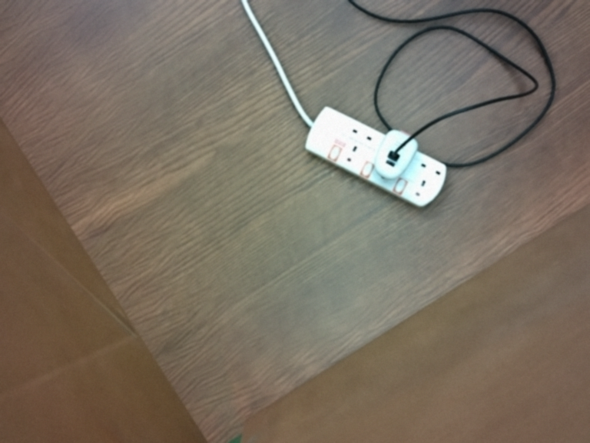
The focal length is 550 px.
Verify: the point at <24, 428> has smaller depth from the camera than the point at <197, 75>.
yes
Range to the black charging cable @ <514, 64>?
~30.3 inches
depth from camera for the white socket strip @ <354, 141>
~31.1 inches
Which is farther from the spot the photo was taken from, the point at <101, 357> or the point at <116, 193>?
the point at <116, 193>
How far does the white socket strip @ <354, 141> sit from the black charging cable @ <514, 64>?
~9.6 inches
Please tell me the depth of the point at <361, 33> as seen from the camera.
~32.1 inches
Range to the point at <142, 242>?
~33.4 inches
